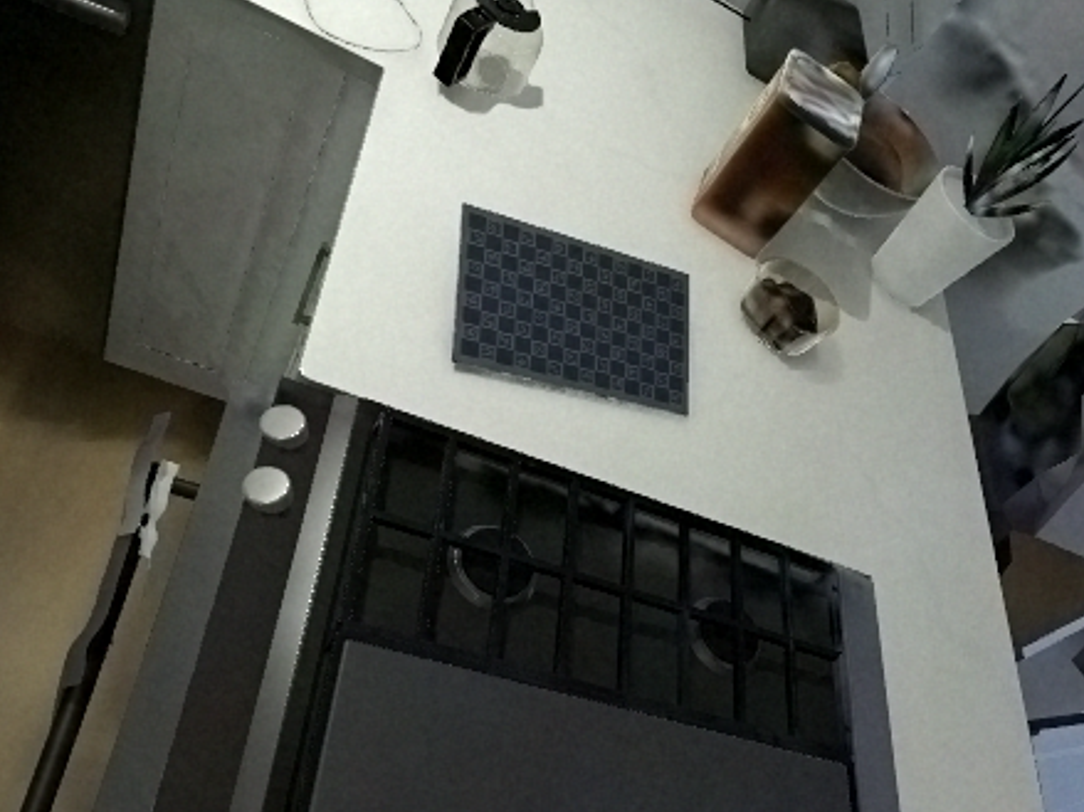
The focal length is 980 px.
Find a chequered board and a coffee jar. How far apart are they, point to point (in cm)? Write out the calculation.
Chequered board: at (574, 324), depth ≈ 112.8 cm
Coffee jar: at (497, 48), depth ≈ 123.3 cm
Difference across the image ≈ 38.5 cm
Depth difference = 123.3 − 112.8 = 10.5 cm
Distance = √(difference across the image² + depth difference²) = √(38.5² + 10.5²) = 39.9 cm
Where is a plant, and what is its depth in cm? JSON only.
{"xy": [976, 225], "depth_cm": 146.5}
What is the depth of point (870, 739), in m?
1.061
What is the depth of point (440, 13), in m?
1.331
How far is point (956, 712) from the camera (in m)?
1.187
